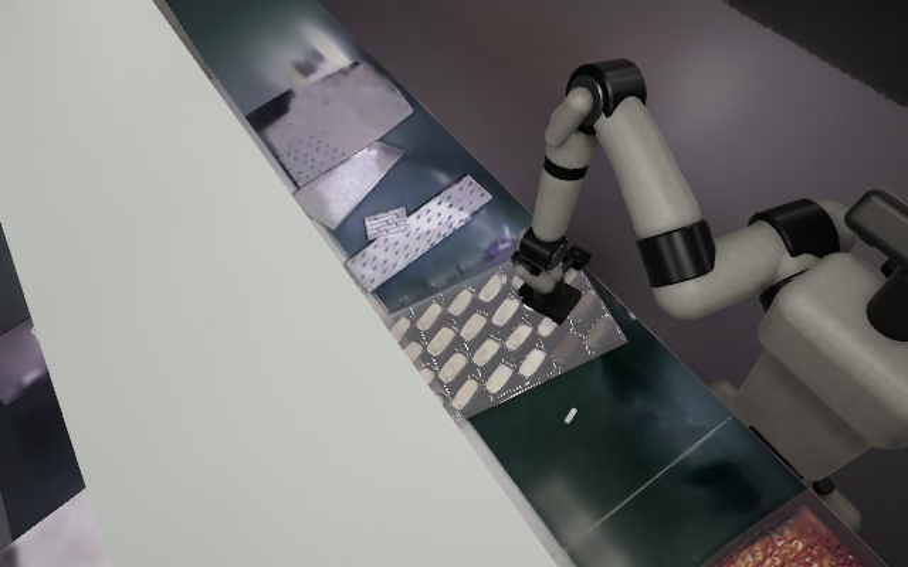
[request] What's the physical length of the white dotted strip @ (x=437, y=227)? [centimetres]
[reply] around 37 centimeters
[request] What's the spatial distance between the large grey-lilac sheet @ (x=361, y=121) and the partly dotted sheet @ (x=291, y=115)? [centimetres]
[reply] around 21 centimeters
